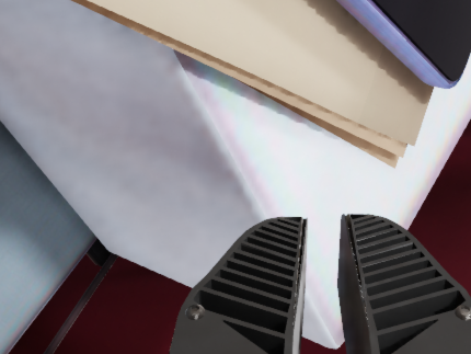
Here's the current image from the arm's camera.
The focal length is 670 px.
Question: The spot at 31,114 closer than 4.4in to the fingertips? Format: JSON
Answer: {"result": false}

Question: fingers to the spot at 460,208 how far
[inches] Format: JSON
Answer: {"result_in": 16.0}

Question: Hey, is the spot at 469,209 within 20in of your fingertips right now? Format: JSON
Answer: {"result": true}

